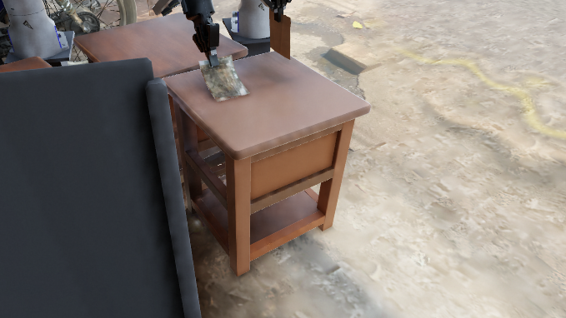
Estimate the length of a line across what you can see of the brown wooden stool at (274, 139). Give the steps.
Actual span ≈ 55.5 cm
Endpoints: (254, 55), (298, 236)
Span in the image = √((298 - 254)² + (236 - 55)²) = 186 px
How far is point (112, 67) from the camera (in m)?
0.417
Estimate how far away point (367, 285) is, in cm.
115.7
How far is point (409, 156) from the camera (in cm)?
161.3
